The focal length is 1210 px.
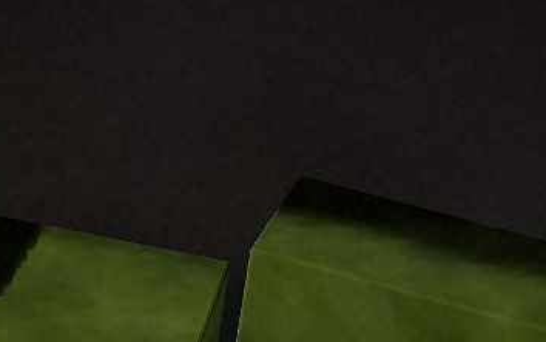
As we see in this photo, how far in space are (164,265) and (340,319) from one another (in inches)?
4.96

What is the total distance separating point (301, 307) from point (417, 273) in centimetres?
4.6

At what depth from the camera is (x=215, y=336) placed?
571 mm

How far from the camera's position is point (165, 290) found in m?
0.544

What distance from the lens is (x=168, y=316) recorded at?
525mm

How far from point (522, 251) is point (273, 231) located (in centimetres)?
10.3

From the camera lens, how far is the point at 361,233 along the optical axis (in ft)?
1.589

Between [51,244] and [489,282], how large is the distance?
212 mm

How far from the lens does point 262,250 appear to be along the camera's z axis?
462 mm

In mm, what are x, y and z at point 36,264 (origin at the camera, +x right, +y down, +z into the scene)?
(-106, 42, 548)

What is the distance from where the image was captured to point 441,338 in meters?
0.453

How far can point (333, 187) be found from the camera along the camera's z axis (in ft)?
1.699

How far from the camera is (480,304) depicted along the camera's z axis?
0.448 meters

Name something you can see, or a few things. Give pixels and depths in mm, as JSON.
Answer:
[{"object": "green box", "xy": [434, 339], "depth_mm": 454}]

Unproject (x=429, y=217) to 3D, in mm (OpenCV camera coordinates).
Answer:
(66, 20, 505)
